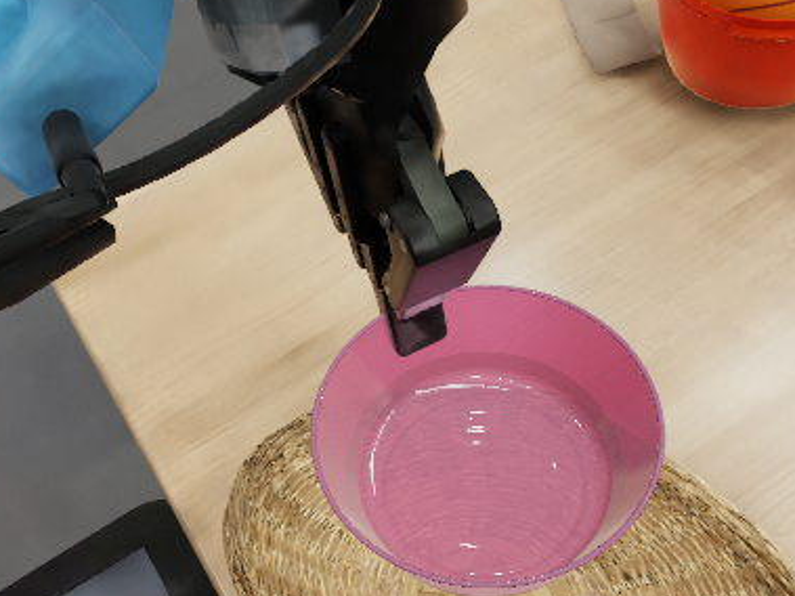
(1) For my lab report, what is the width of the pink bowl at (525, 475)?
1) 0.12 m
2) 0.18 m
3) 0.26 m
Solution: 1
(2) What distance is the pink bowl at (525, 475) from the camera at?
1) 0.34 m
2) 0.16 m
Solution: 1
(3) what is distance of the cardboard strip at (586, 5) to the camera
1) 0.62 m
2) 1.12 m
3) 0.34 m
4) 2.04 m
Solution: 1
